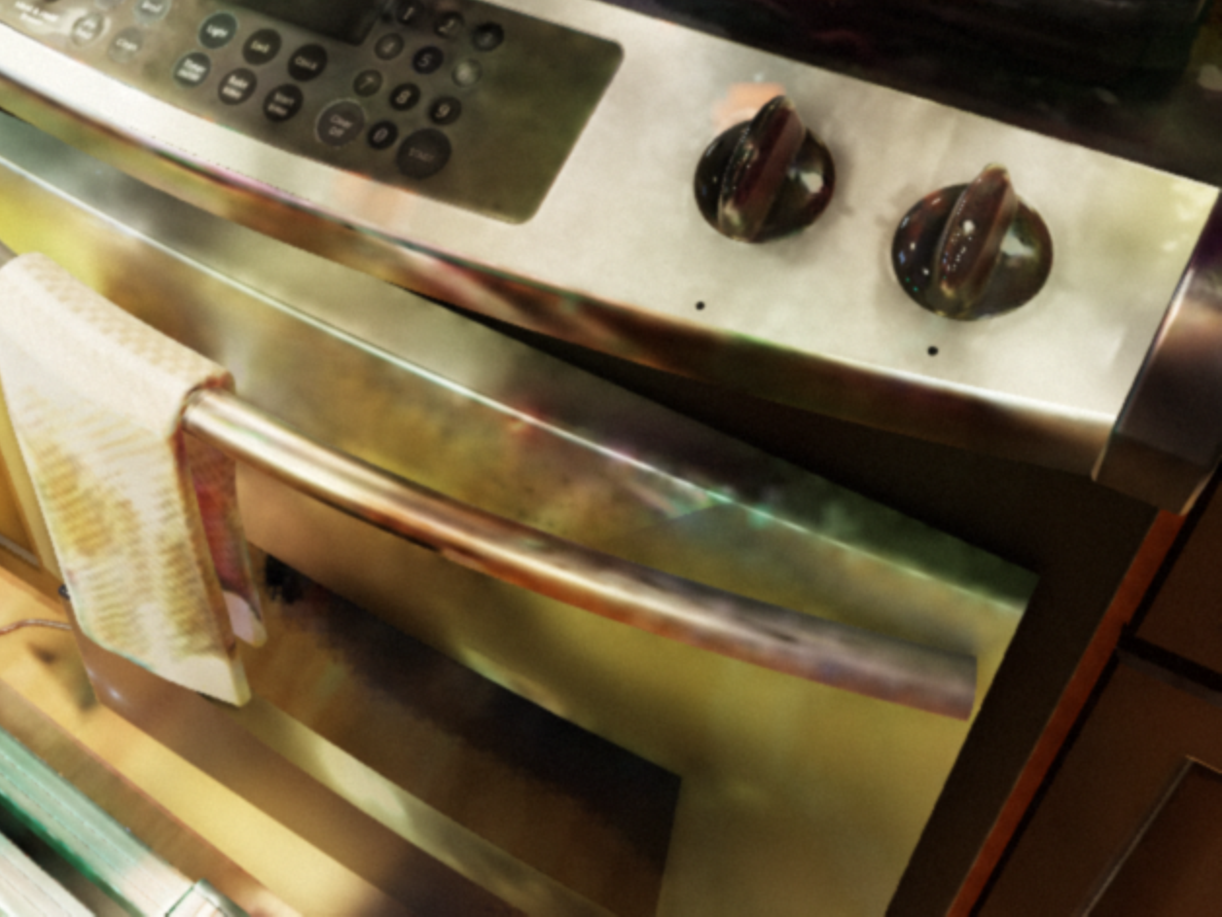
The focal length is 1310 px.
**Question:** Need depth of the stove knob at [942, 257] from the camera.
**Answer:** 422 millimeters.

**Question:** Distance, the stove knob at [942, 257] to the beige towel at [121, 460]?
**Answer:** 449 millimeters.

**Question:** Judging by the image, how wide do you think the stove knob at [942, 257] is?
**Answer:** 51 millimeters.

